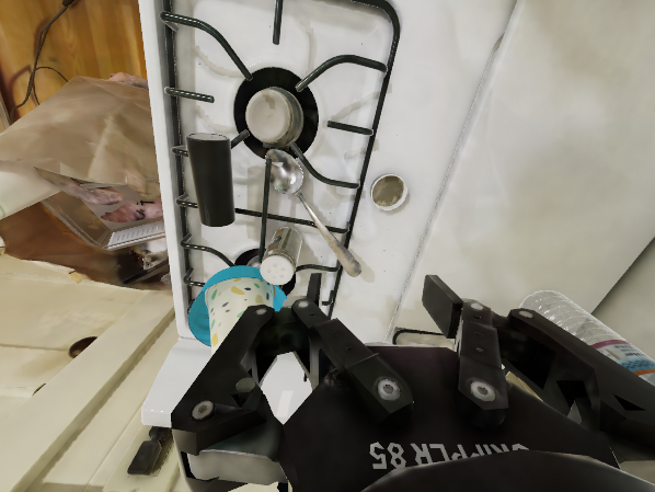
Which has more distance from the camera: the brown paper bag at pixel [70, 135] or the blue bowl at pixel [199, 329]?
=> The brown paper bag, by depth.
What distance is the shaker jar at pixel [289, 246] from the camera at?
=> 310 millimeters, roughly.
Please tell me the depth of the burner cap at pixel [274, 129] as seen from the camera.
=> About 289 millimeters.
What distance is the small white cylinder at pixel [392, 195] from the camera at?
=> About 315 millimeters.
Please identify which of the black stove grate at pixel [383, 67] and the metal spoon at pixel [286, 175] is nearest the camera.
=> The black stove grate, by the look of it.
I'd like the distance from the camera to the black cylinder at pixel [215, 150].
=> Somewhere near 232 millimeters.
